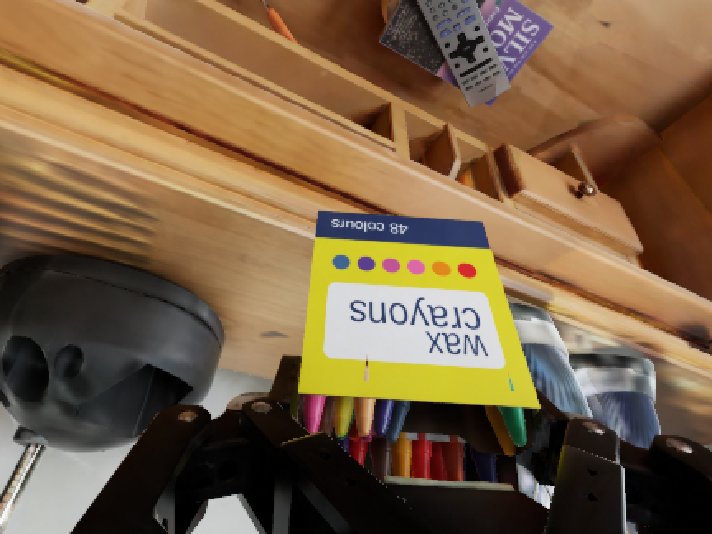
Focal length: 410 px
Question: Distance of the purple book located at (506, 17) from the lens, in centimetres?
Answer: Close to 45.9cm.

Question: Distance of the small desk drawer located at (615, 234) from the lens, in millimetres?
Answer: It's roughly 512mm from the lens.

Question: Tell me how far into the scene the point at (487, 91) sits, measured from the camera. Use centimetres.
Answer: About 50.9cm from the camera.

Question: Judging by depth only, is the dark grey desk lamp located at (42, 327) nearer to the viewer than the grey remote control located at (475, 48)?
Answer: yes

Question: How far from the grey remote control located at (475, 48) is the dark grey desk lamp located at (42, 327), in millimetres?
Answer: Close to 490mm.

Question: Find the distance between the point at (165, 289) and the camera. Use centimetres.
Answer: The depth is 26.1cm.

